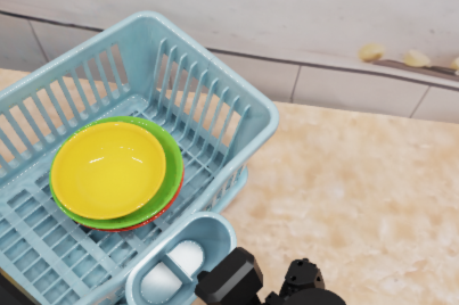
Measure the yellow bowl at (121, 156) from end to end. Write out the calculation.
Physical size ≈ 14.6 cm
Opposite edges: (57, 196), (160, 144)
Size in the image = sqrt((160 - 57)^2 + (196 - 144)^2) = 115 px
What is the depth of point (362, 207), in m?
0.748
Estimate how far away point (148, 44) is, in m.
0.663
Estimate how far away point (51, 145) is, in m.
0.653
